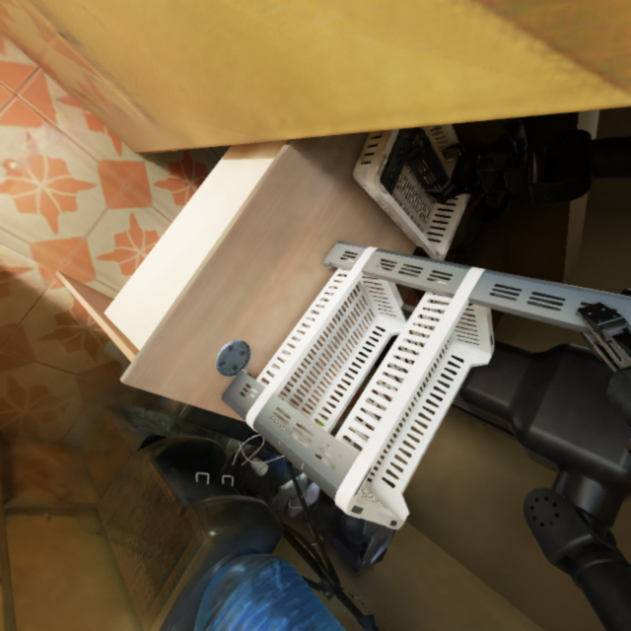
Q: From this vantage point, how far off is the white basket @ <369, 180>? A rough figure will do.
A: 0.62 m.
Q: Q: distance between the black water dispenser @ <151, 514> and the white basket @ <369, 180>? A rough figure will do.
A: 0.92 m.
Q: From this vantage point, how far off is the grey slotted panel @ <293, 453>? A rough figure will do.
A: 0.48 m.
